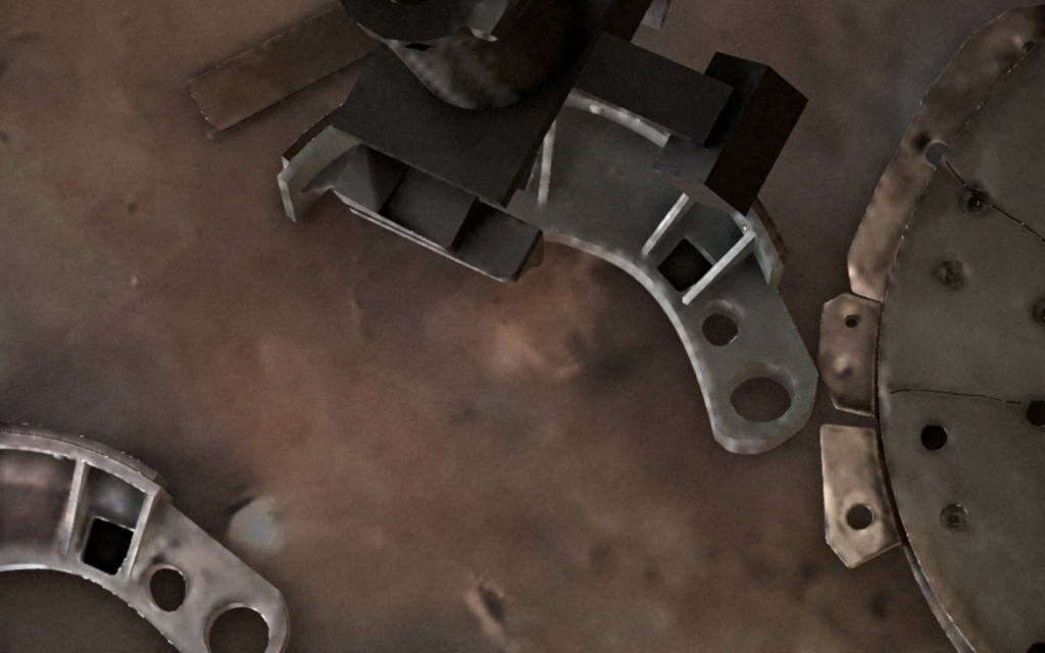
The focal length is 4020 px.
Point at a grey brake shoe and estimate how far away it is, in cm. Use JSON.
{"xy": [88, 508], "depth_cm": 140.3}
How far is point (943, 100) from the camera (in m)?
1.412
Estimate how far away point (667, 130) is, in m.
1.231
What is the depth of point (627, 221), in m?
1.407
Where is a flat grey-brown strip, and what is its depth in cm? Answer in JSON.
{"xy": [230, 106], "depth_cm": 146.2}
